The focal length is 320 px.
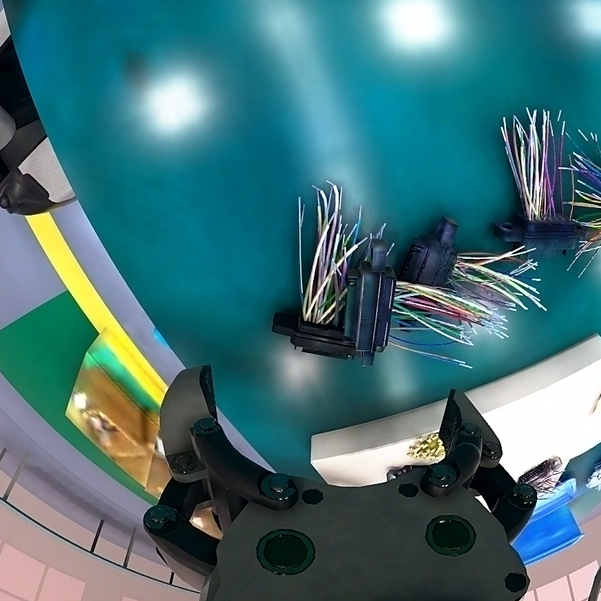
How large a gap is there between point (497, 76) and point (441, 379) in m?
0.276

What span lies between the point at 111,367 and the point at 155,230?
4.110 feet

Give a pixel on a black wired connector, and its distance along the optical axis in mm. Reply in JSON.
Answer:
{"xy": [317, 329], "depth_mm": 238}

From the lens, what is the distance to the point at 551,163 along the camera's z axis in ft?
0.578

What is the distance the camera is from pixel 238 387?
31.7cm

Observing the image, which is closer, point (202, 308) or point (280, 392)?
point (202, 308)

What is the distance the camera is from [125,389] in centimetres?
123.6

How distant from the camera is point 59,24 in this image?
126 mm

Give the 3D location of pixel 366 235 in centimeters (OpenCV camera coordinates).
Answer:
(4.7, -4.6, 22.1)

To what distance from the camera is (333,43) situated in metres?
0.150

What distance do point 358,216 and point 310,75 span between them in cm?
10.1

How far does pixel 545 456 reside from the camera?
0.348 metres

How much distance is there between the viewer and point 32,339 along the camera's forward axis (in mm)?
1342

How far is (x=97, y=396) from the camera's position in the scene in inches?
49.38

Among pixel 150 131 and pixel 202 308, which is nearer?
pixel 150 131

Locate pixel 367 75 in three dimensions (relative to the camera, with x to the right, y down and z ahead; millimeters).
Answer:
(42, -138, 161)

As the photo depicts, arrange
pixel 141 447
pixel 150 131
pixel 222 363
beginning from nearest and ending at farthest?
pixel 150 131 → pixel 222 363 → pixel 141 447

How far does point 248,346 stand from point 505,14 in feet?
1.113
